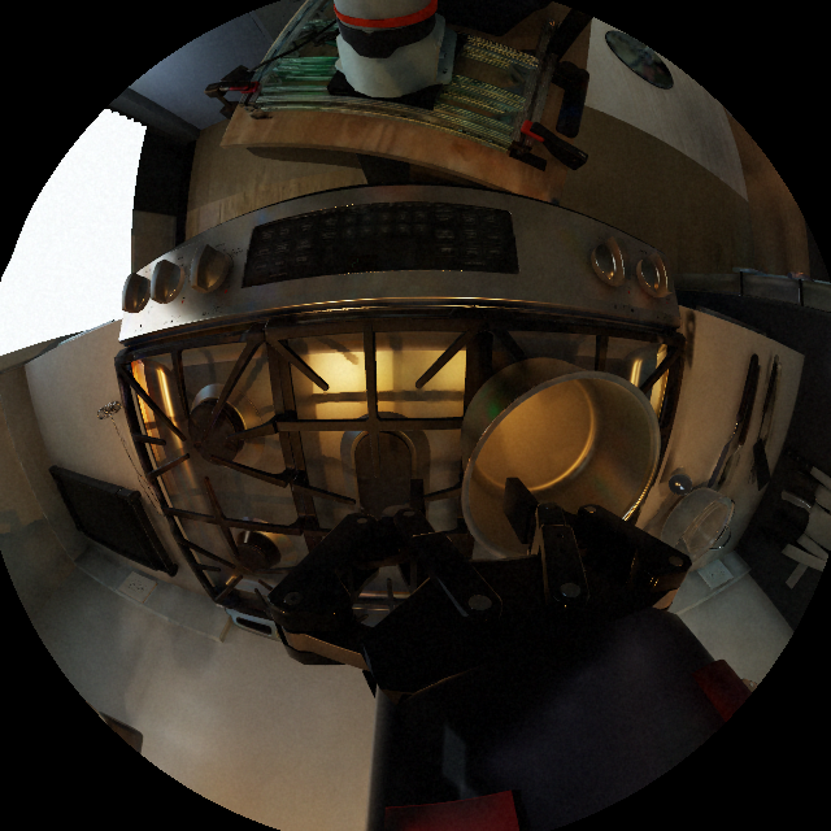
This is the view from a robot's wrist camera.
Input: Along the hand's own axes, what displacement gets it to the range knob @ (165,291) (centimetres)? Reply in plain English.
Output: The TCP reaches the range knob @ (165,291) after a tool-frame translation of 32 cm to the left, 17 cm up and 12 cm forward.
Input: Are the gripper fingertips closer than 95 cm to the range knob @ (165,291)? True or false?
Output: true
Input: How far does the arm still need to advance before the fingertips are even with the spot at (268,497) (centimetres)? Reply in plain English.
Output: I'd say 24 cm.
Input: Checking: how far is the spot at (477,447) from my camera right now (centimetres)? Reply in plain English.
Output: The camera is 18 cm from the spot at (477,447).
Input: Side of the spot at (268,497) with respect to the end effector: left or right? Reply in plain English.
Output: Left for the spot at (268,497).
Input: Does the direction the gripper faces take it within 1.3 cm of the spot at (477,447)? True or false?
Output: false
